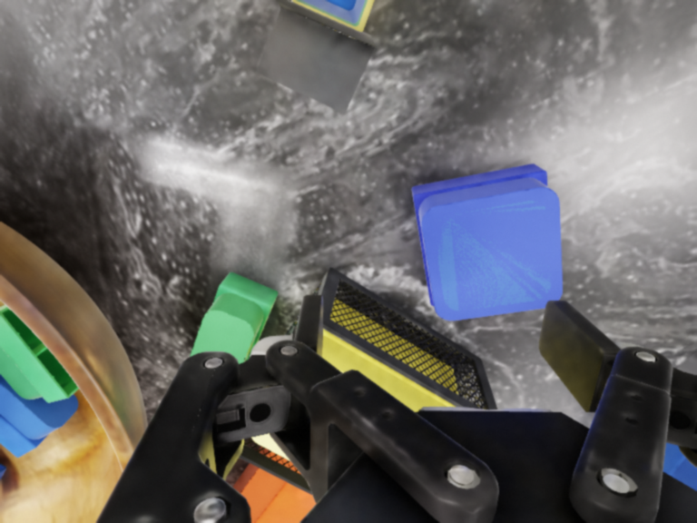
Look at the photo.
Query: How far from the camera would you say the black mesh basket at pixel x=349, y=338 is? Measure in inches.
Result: The black mesh basket at pixel x=349, y=338 sits about 8.0 inches away.
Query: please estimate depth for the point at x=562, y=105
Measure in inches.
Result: Roughly 8.3 inches.
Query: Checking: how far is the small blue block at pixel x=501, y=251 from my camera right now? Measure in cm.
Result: The small blue block at pixel x=501, y=251 sits about 20.1 centimetres away.
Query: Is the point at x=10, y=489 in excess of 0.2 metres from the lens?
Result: Yep
